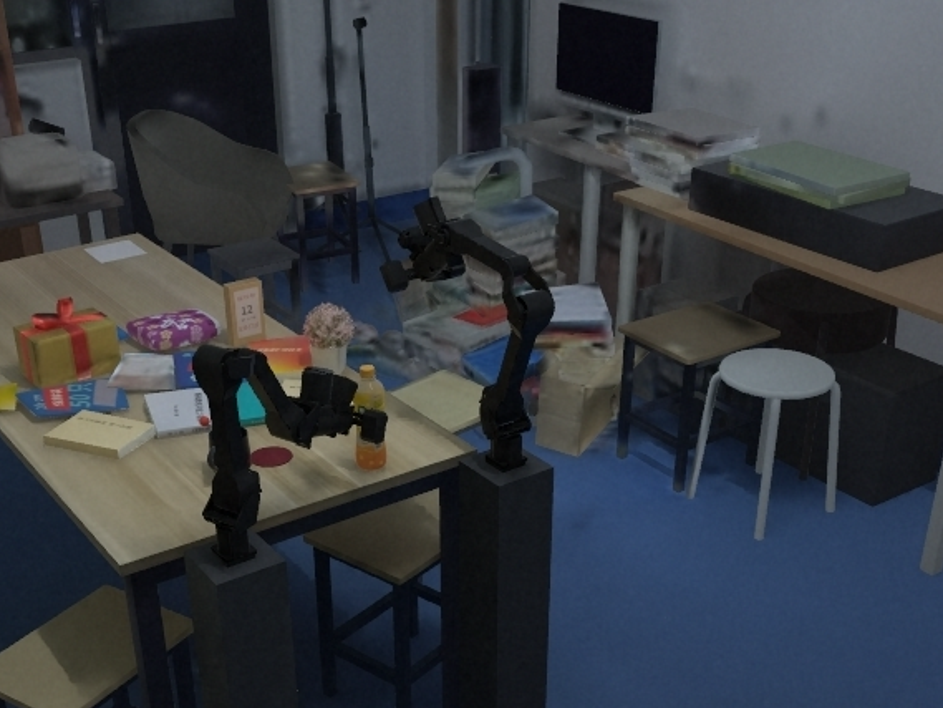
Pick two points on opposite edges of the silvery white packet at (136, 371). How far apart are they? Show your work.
Actual size: about 13.8 cm
Edges: (114, 371), (173, 371)
Apparent size = 173 - 114 = 59 px
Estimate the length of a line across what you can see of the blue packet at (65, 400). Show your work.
Actual size: about 22.1 cm
Edges: (26, 406), (124, 392)
Apparent size = sqrt((124 - 26)^2 + (406 - 392)^2) = 99 px
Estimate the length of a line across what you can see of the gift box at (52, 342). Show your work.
Actual size: about 24.4 cm
Edges: (16, 350), (117, 330)
Apparent size = sqrt((117 - 16)^2 + (350 - 330)^2) = 103 px
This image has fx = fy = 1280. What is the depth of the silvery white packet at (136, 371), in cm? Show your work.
Distance from the camera = focal length * actual size / apparent size = 1280 * 13.8 / 59 = 299.4 cm
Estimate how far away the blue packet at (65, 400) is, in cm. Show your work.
Distance from the camera = focal length * actual size / apparent size = 1280 * 22.1 / 99 = 285.7 cm
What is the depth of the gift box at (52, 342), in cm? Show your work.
Distance from the camera = focal length * actual size / apparent size = 1280 * 24.4 / 103 = 303.2 cm
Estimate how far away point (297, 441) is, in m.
2.36
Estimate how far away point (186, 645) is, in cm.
265.0
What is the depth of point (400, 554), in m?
2.84
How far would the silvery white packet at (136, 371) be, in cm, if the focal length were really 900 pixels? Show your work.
Distance from the camera = focal length * actual size / apparent size = 900 * 13.8 / 59 = 210.5 cm
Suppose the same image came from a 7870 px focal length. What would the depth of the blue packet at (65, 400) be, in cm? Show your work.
Distance from the camera = focal length * actual size / apparent size = 7870 * 22.1 / 99 = 1756.8 cm
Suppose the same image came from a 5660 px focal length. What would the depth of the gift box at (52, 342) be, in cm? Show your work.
Distance from the camera = focal length * actual size / apparent size = 5660 * 24.4 / 103 = 1340.8 cm
